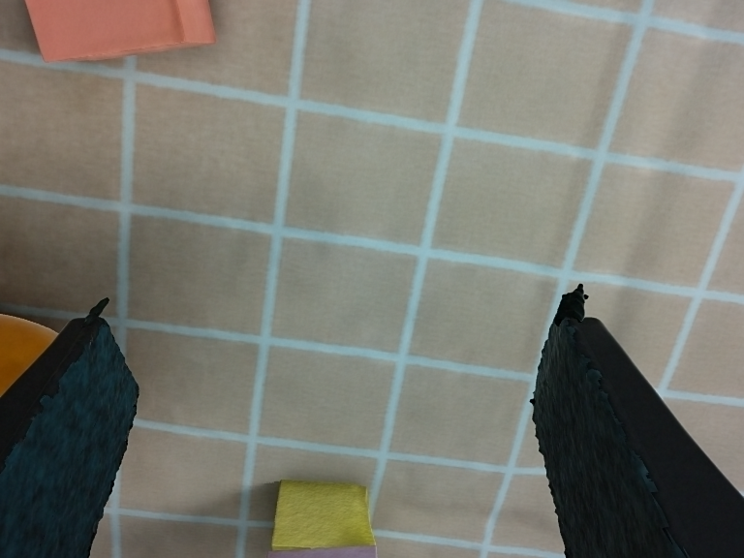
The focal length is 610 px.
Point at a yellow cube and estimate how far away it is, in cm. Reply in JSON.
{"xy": [335, 505], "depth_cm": 21.5}
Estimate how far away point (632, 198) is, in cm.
19.2
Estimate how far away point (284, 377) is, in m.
0.212
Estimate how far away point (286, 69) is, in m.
0.176
